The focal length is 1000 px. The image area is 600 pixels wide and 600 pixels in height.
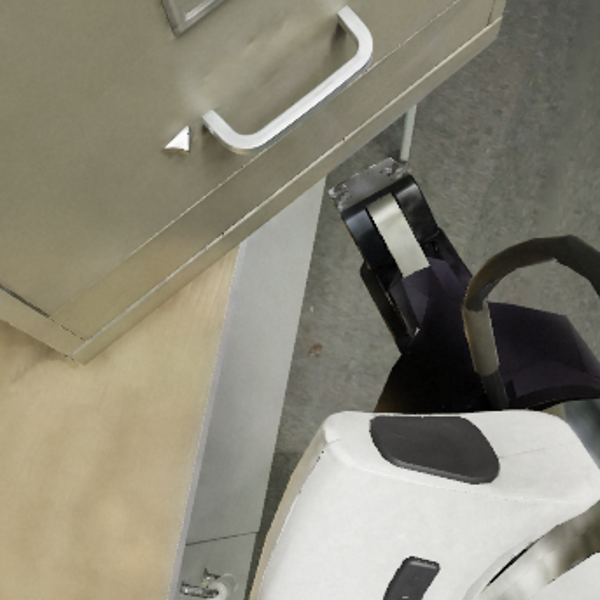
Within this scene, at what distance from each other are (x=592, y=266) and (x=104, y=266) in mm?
416

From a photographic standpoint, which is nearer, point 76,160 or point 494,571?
point 494,571

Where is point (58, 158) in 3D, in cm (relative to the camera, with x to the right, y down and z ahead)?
(-10.3, -6.1, 42.9)

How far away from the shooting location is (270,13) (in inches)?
17.74

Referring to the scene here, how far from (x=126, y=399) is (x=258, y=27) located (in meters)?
0.32

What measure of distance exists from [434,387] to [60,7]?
18.2 centimetres

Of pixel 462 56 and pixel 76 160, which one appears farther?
pixel 462 56

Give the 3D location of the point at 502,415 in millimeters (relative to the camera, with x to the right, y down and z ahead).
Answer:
(52, 29, 255)

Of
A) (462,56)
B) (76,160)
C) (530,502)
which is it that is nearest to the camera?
(530,502)

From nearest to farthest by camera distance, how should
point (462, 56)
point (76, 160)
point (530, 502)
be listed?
point (530, 502) < point (76, 160) < point (462, 56)

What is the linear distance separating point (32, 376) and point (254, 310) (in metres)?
0.34

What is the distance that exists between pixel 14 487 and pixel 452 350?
465 millimetres

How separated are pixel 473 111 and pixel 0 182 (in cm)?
134.5

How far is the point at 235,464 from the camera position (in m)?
1.05

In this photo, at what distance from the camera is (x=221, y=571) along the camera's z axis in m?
1.10

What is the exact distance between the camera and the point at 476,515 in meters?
0.23

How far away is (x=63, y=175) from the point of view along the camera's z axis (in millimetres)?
446

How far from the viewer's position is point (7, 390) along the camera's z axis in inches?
27.46

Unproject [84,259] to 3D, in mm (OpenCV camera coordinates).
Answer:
(-115, -22, 540)

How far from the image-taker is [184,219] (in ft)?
1.96

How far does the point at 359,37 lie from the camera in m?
0.50

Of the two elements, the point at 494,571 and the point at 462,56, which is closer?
the point at 494,571

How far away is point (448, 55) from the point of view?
685mm
